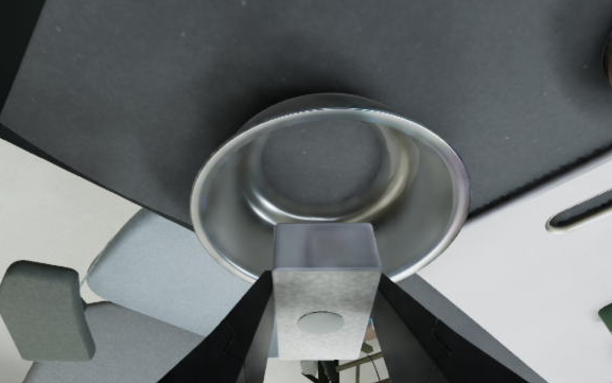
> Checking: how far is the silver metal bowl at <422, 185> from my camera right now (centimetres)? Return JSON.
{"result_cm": 19.8}
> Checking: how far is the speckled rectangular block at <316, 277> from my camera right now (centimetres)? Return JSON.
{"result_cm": 12.0}
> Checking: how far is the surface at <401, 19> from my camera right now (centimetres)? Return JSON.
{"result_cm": 15.6}
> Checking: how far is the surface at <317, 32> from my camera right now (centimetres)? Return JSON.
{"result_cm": 15.8}
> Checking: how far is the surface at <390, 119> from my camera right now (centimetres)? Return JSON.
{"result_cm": 13.6}
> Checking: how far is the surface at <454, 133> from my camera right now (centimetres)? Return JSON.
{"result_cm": 19.6}
